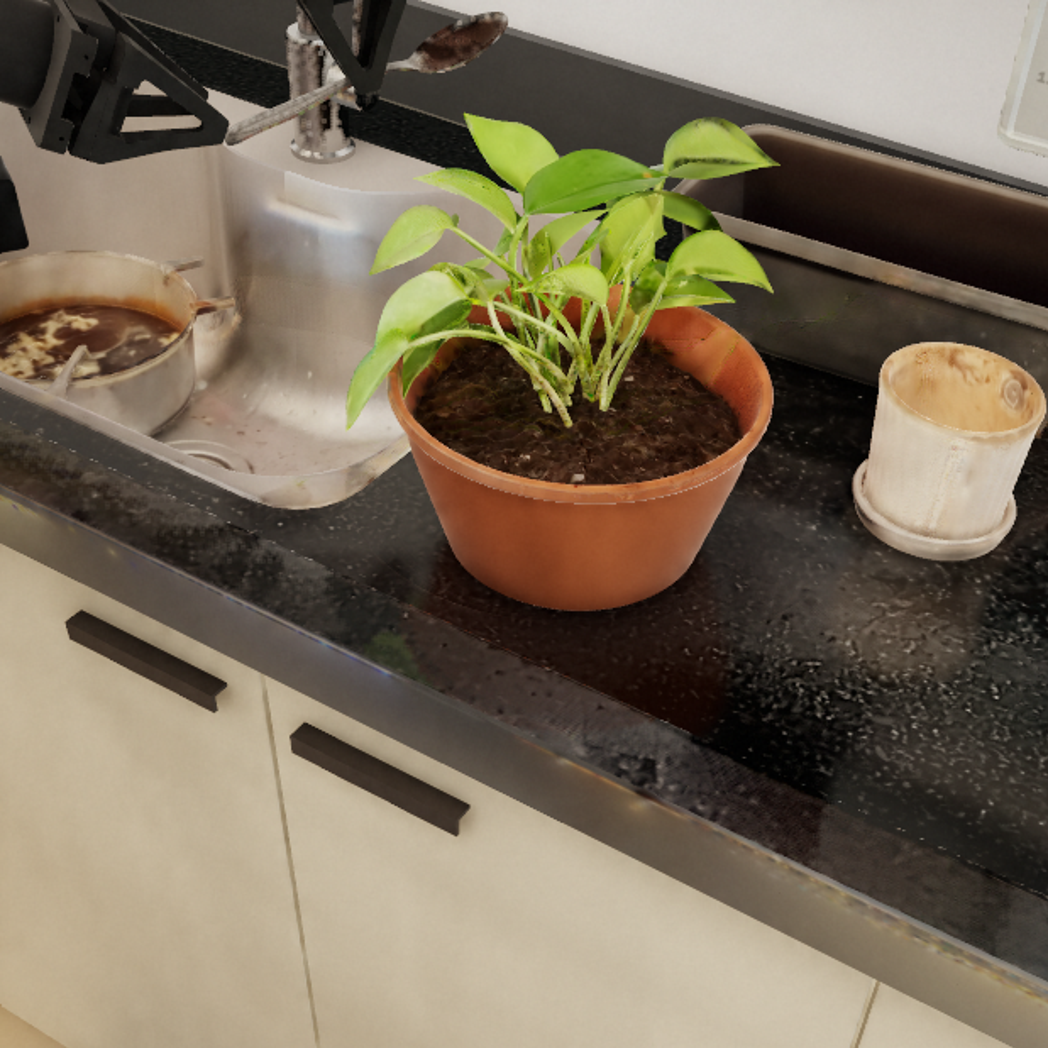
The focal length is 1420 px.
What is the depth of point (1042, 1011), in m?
0.635
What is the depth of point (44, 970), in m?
1.351
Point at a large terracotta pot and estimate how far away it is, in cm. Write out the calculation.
Position in the image: (584, 415)
Edge pixels: (553, 609), (566, 155)
Size in the image = √((566 - 553)² + (609 - 155)²) = 454 px
Real size ≈ 24.3 cm
Depth = focal length · real size / size in the image = 1420 · 24.3 / 454 = 76.0 cm
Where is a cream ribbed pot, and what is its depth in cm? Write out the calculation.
Position in the image: (957, 474)
Edge pixels: (921, 556), (974, 347)
Size in the image = √((974 - 921)² + (556 - 347)²) = 216 px
Real size ≈ 13.4 cm
Depth = focal length · real size / size in the image = 1420 · 13.4 / 216 = 88.1 cm
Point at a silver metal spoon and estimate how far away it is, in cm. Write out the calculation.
Position in the image: (457, 53)
Edge pixels: (404, 71), (507, 19)
Size in the image = √((507 - 404)² + (71 - 19)²) = 115 px
Real size ≈ 7.3 cm
Depth = focal length · real size / size in the image = 1420 · 7.3 / 115 = 90.1 cm
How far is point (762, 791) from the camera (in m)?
0.696
